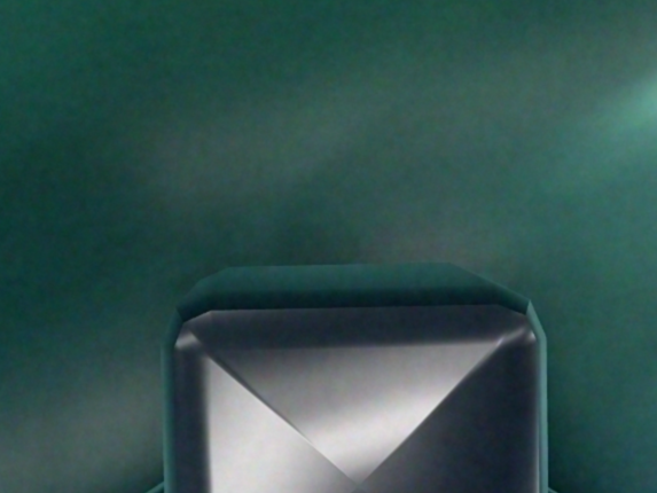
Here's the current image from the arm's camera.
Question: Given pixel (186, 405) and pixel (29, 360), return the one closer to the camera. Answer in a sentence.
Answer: Between pixel (29, 360) and pixel (186, 405), the nearer to the camera turns out to be pixel (186, 405).

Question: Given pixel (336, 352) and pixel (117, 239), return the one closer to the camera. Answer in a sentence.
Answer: Between pixel (117, 239) and pixel (336, 352), the nearer to the camera turns out to be pixel (336, 352).

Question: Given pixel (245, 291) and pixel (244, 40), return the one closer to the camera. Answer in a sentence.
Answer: Between pixel (244, 40) and pixel (245, 291), the nearer to the camera turns out to be pixel (245, 291).

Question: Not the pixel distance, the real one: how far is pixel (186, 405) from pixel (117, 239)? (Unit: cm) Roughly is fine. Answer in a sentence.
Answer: As the crow flies, pixel (186, 405) to pixel (117, 239) is 5 centimetres.

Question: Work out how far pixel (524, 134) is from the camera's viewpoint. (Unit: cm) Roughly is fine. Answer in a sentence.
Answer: The camera sees pixel (524, 134) at a depth of 14 centimetres.

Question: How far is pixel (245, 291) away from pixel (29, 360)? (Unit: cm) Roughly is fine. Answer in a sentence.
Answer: The 3D distance between pixel (245, 291) and pixel (29, 360) comes to 5 centimetres.

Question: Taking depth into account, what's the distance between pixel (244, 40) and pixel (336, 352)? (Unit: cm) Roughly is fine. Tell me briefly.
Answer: Straight-line distance, pixel (244, 40) to pixel (336, 352): 5 centimetres.

